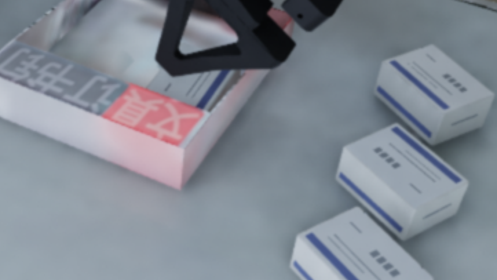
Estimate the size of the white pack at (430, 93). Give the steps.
Actual span ≈ 6.4 cm
Edge pixels: (388, 59), (474, 129)
Span in the image = √((474 − 388)² + (129 − 59)²) = 111 px
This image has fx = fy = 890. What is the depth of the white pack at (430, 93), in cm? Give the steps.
Depth = focal length × actual span / span in the image = 890 × 6.4 / 111 = 51.3 cm
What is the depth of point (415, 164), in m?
0.46
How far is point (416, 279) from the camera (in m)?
0.41
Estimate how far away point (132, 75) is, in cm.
54.3
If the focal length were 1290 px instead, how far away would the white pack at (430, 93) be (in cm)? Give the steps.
Depth = focal length × actual span / span in the image = 1290 × 6.4 / 111 = 74.4 cm
